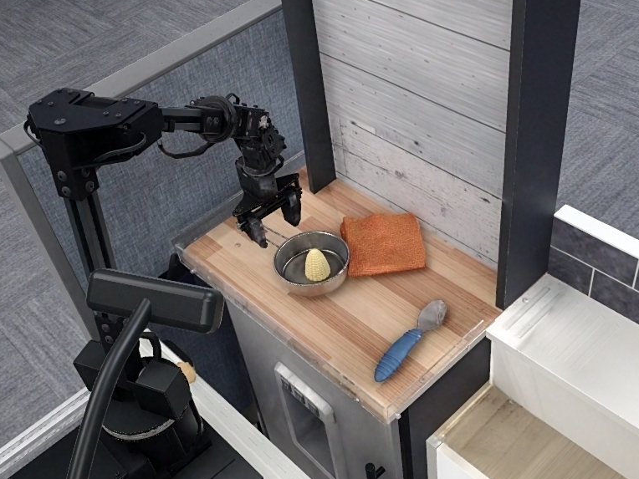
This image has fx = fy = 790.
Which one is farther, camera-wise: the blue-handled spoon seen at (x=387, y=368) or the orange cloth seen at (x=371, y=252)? the orange cloth
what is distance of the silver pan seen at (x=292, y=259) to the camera approx. 101.8 centimetres
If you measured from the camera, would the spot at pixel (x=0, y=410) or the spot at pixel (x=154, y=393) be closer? the spot at pixel (x=154, y=393)
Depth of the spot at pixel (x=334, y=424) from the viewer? approx. 100.2 centimetres
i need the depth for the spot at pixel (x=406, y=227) approx. 102.2 centimetres
